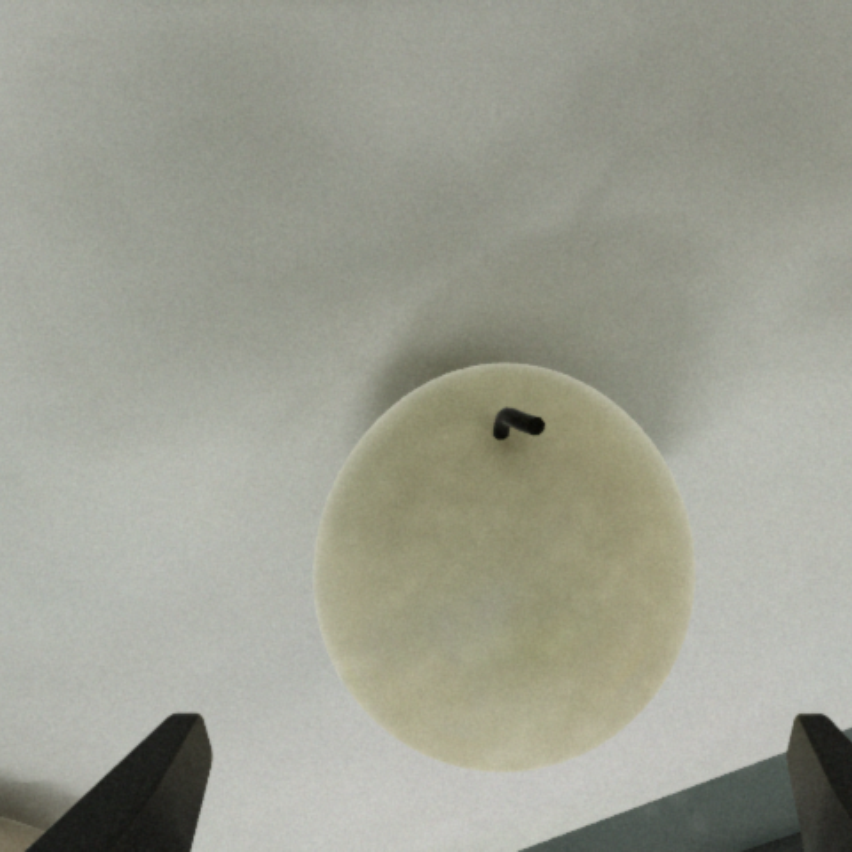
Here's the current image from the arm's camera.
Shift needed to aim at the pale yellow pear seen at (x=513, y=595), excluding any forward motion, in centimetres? 0.2 to the right, 1.7 up
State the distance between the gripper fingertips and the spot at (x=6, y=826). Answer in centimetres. 29.0
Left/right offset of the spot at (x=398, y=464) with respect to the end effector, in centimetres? 1.6 to the left
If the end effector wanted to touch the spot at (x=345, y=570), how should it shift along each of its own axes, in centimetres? 2.6 to the left, 1.2 up, 2.4 forward
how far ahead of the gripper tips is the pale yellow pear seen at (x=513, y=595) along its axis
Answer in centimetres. 1.1
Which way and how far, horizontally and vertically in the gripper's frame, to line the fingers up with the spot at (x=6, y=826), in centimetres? 19.3 to the left, 18.5 down
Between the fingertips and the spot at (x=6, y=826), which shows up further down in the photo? the spot at (x=6, y=826)
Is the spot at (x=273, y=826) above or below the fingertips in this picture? below
